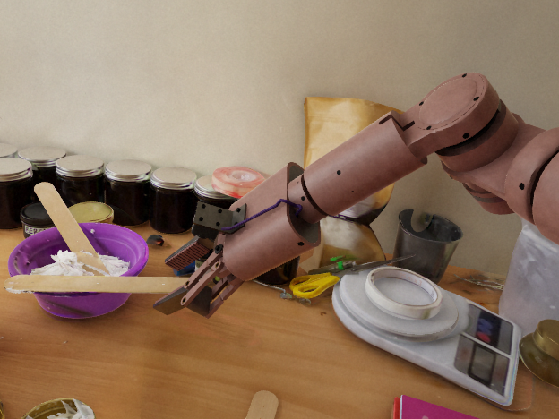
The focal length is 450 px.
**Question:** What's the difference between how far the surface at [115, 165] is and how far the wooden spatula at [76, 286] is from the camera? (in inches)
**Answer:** 9.8 inches

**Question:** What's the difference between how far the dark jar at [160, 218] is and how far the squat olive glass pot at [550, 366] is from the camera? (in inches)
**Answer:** 7.2 inches

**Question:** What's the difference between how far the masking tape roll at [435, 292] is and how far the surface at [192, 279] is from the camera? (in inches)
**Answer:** 6.4 inches

